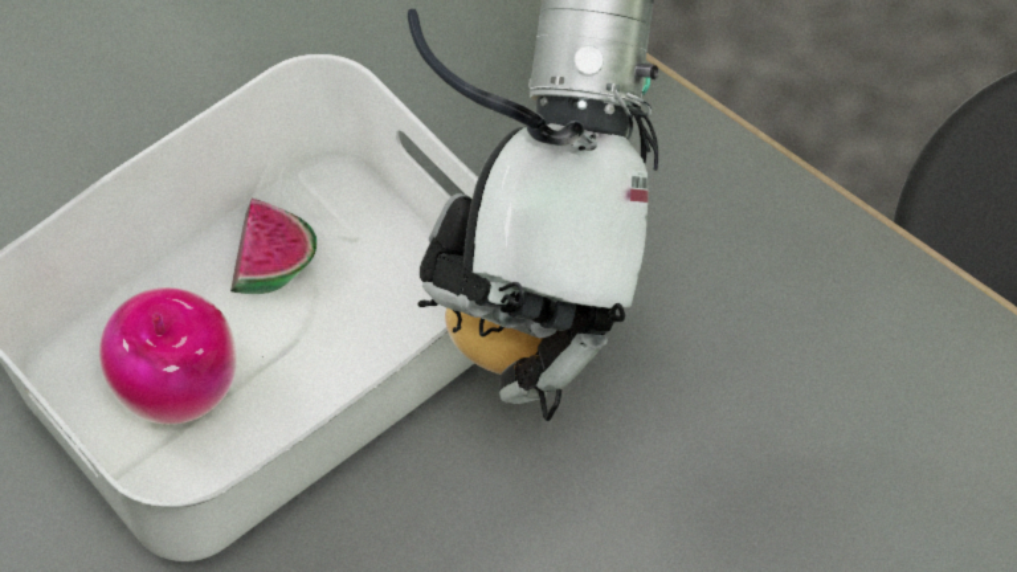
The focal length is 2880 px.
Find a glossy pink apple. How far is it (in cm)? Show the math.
Position in the image: (182, 374)
Opposite edges: (99, 355), (237, 355)
Span in pixels = 237 - 99 = 138 px
Actual span ≈ 7.9 cm
Distance = focal length × actual span / span in pixels = 2880 × 7.9 / 138 = 164.9 cm
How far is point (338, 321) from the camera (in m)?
1.736
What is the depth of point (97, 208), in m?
1.692
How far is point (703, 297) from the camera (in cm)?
173.8
